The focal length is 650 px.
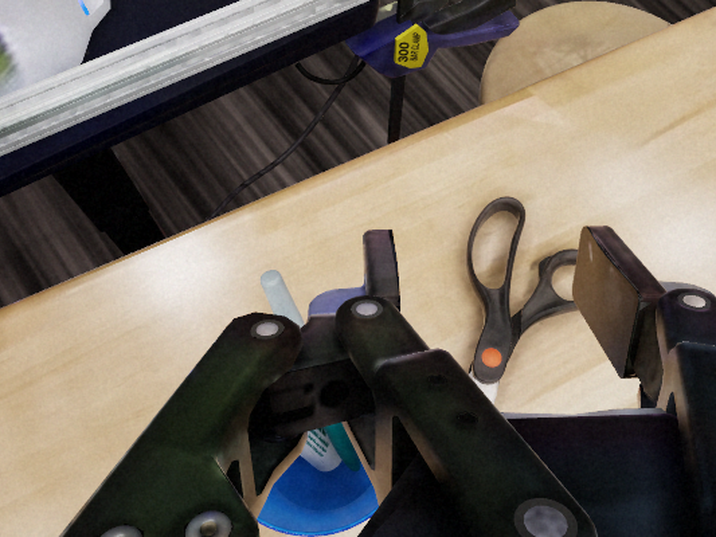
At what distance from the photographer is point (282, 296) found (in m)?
0.242

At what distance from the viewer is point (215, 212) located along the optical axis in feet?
2.345

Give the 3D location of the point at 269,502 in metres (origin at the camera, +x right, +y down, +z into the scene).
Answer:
(-0.039, 0.102, 0.285)

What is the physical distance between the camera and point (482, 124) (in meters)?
0.420

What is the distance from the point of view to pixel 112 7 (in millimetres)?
503

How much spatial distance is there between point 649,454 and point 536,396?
274 mm

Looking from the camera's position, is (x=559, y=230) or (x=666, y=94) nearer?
(x=559, y=230)

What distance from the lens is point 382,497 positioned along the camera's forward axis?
0.112m

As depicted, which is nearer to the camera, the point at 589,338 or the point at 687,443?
the point at 687,443

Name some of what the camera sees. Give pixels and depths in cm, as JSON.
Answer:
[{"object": "black scissors", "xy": [499, 338], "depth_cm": 35.1}]

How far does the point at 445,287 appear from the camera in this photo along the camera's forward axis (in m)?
0.377

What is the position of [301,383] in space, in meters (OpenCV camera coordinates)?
(-0.010, 0.021, 0.117)

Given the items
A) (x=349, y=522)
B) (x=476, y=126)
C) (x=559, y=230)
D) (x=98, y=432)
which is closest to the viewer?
(x=349, y=522)

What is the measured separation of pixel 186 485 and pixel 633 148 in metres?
0.401

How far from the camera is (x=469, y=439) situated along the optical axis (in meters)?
0.084

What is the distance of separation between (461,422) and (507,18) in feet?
2.167

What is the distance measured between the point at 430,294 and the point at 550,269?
0.231ft

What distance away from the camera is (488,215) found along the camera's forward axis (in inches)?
15.16
